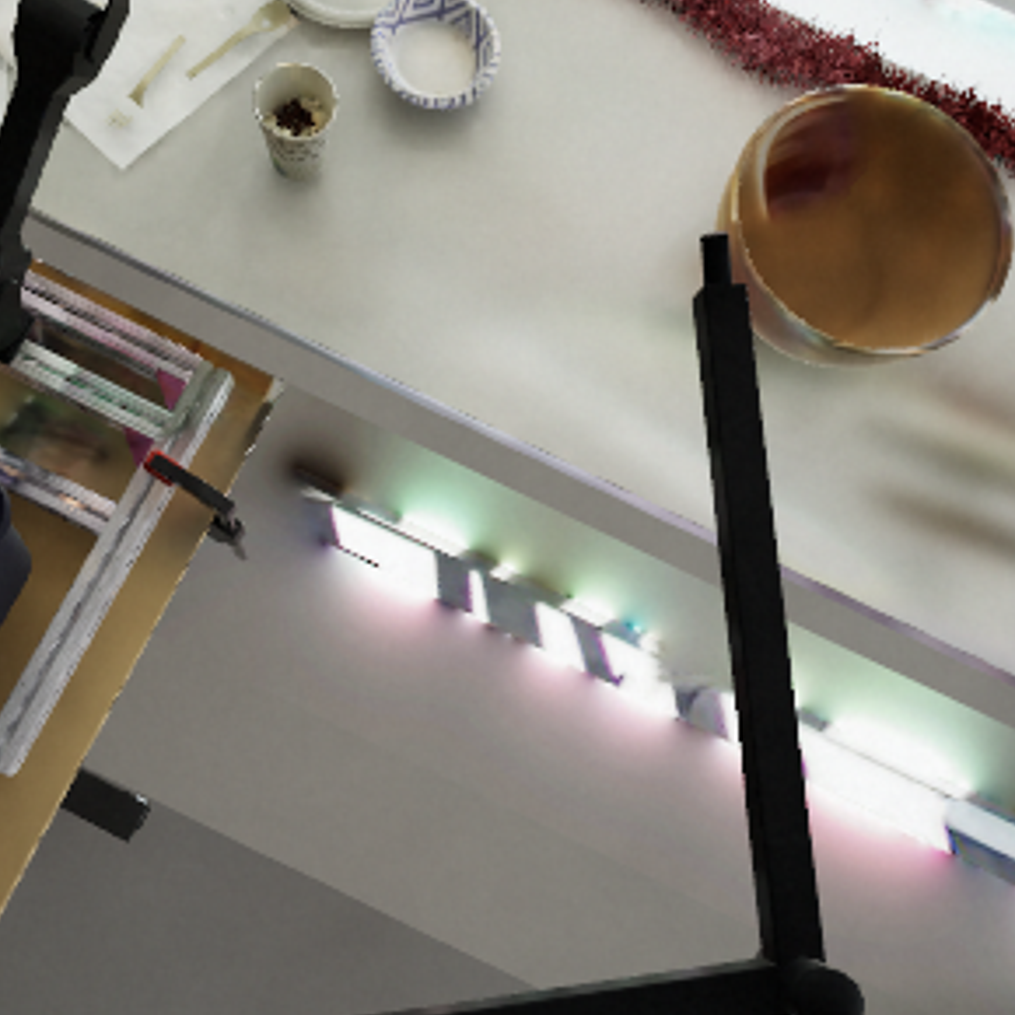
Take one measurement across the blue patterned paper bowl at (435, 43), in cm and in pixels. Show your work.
Real size ≈ 14.9 cm
Edge pixels: (371, 47), (499, 47)
Size in the image = 499 - 371 = 128 px
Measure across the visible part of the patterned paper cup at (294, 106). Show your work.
Real size ≈ 12.3 cm
Edge pixels: (294, 63), (294, 181)
Size in the image = 181 - 63 = 118 px
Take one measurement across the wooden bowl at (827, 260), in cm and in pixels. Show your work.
Real size ≈ 30.6 cm
Edge pixels: (820, 91), (909, 358)
Size in the image = sqrt((909 - 820)^2 + (358 - 91)^2) = 281 px
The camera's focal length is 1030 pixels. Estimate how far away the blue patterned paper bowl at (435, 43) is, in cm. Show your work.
Distance = focal length * real size / size in the image = 1030 * 14.9 / 128 = 119.9 cm
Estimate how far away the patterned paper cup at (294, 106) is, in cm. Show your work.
Distance = focal length * real size / size in the image = 1030 * 12.3 / 118 = 107.4 cm
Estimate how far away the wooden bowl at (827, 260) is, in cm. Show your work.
Distance = focal length * real size / size in the image = 1030 * 30.6 / 281 = 112.2 cm
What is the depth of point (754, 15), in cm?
121.2
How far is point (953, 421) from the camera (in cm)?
118.9
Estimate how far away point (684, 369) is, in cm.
118.1
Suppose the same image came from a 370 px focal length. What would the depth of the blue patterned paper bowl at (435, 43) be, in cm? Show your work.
Distance = focal length * real size / size in the image = 370 * 14.9 / 128 = 43.1 cm
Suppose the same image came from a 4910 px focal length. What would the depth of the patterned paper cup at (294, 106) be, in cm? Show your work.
Distance = focal length * real size / size in the image = 4910 * 12.3 / 118 = 511.8 cm
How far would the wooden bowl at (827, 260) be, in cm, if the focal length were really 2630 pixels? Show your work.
Distance = focal length * real size / size in the image = 2630 * 30.6 / 281 = 286.4 cm
